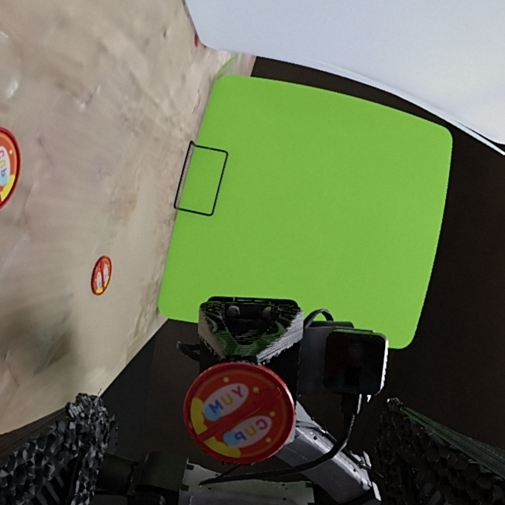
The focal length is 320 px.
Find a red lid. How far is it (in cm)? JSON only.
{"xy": [239, 415], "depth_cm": 13.4}
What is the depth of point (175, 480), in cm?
38.4
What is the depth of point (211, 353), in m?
0.212
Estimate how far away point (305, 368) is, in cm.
23.7
